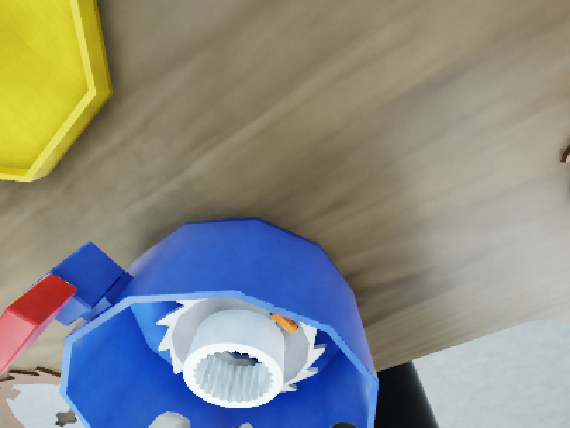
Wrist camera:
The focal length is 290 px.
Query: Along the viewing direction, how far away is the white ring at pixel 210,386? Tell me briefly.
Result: Its depth is about 194 mm.
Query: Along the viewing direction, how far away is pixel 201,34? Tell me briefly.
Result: Its depth is about 163 mm.
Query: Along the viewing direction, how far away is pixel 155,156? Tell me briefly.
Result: Its depth is about 187 mm.
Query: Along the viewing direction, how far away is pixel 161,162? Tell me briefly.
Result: Its depth is about 188 mm.
